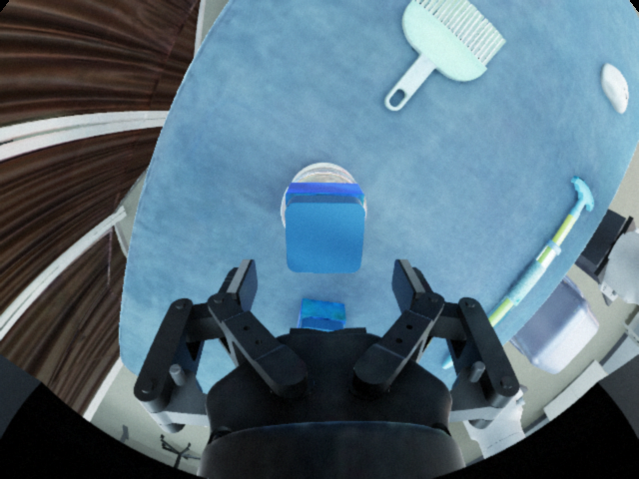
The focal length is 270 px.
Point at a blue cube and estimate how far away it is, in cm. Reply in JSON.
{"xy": [312, 208], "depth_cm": 19.2}
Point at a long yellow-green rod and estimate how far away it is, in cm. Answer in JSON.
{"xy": [580, 187], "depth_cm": 28.2}
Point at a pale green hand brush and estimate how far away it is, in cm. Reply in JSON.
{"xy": [429, 46], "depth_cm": 22.8}
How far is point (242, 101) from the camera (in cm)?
26.8
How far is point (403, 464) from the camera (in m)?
0.035
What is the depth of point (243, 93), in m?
0.264
